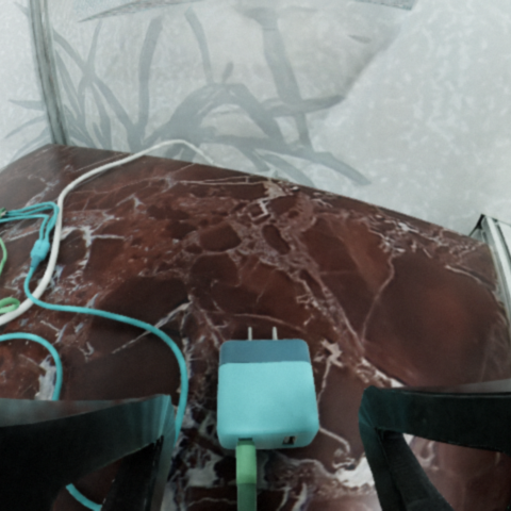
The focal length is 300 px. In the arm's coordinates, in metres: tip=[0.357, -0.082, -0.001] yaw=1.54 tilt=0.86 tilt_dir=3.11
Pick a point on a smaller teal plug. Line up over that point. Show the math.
Smaller teal plug: pixel (280, 405)
Where the gripper would land: (259, 457)
Error right in the picture ≈ 0.008 m
Error up in the picture ≈ 0.015 m
Picture right, in the arm's axes = (cos(yaw), sin(yaw)) = (cos(1.54), sin(1.54)) = (0.031, 1.000)
Picture up, in the arm's axes = (-sin(yaw), cos(yaw)) = (-1.000, 0.031)
Move = error right · picture right + error up · picture up = 0.008 · (0.031, 1.000) + 0.015 · (-1.000, 0.031) = (-0.015, 0.008) m
New position = tip + move = (0.357, -0.082) + (-0.015, 0.008) = (0.342, -0.074) m
Distance to move = √((-0.015)² + 0.008²) = 0.017 m
Already lined up (within 0.02 m)? 0.017 < 0.02, so yes
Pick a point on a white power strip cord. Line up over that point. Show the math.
White power strip cord: pixel (38, 290)
Where the gripper would land: (259, 457)
Error right in the picture ≈ -0.153 m
Error up in the picture ≈ 0.095 m
Picture right, in the arm's axes = (cos(yaw), sin(yaw)) = (cos(1.54), sin(1.54)) = (0.031, 1.000)
Picture up, in the arm's axes = (-sin(yaw), cos(yaw)) = (-1.000, 0.031)
Move = error right · picture right + error up · picture up = -0.153 · (0.031, 1.000) + 0.095 · (-1.000, 0.031) = (-0.100, -0.150) m
New position = tip + move = (0.357, -0.082) + (-0.100, -0.150) = (0.257, -0.232) m
Distance to move = √((-0.100)² + (-0.150)²) = 0.180 m
Already lined up (within 0.02 m)? 0.180 ≥ 0.02, so no
